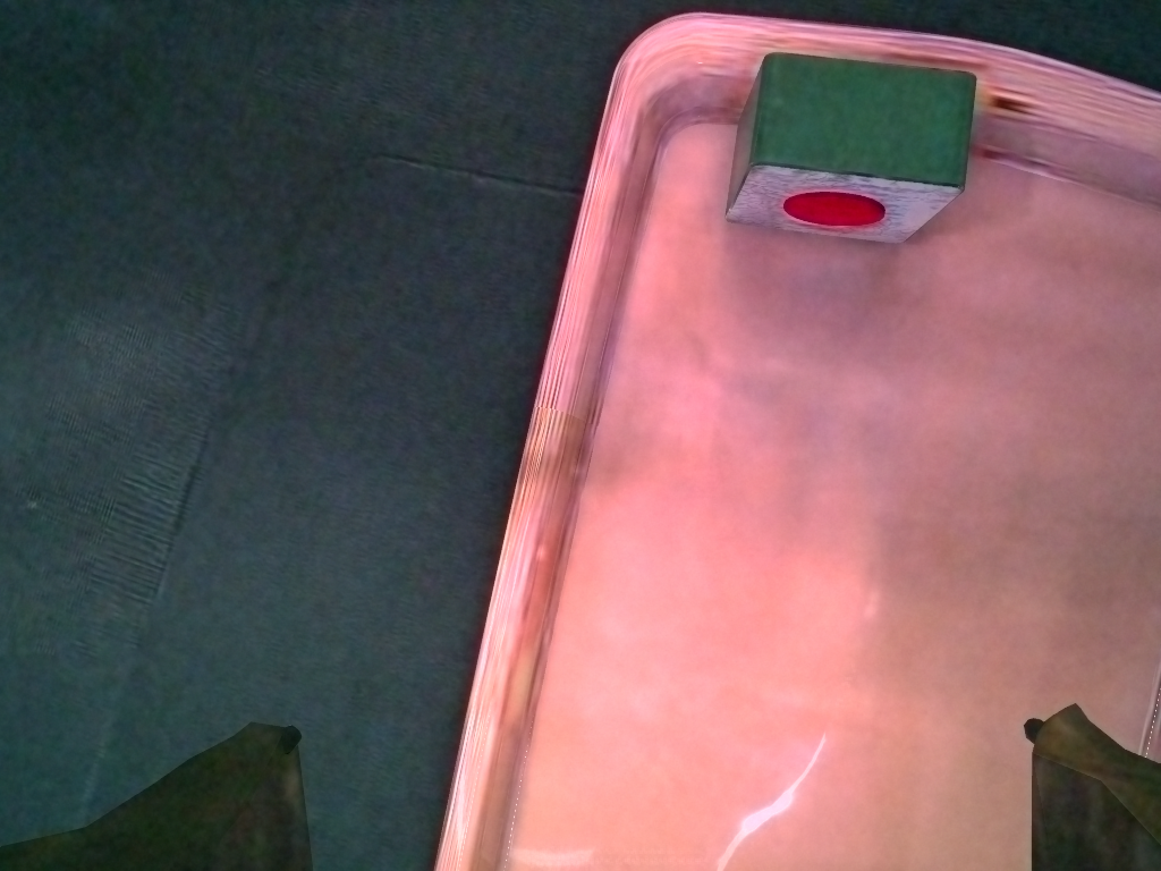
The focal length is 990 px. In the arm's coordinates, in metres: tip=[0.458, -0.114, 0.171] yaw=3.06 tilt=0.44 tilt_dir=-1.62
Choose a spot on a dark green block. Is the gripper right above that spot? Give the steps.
Dark green block: pixel (847, 140)
Spot straight below the gripper: (616, 590)
Offset right in the picture ≈ 0.038 m
Offset up in the picture ≈ 0.082 m
Picture right, in the arm's axes = (cos(yaw), sin(yaw)) = (cos(3.06), sin(3.06)) = (-0.997, 0.082)
Picture up, in the arm's axes = (-sin(yaw), cos(yaw)) = (-0.082, -0.997)
Move = offset right × picture right + offset up × picture up = 0.038 × (-0.997, 0.082) + 0.082 × (-0.082, -0.997) = (-0.045, -0.079) m
Goal = tip + move = (0.458, -0.114) + (-0.045, -0.079) = (0.413, -0.193) m
Distance to move = √((-0.045)² + (-0.079)²) = 0.091 m
Lined up (within 0.02 m)? 0.091 ≥ 0.02, so no
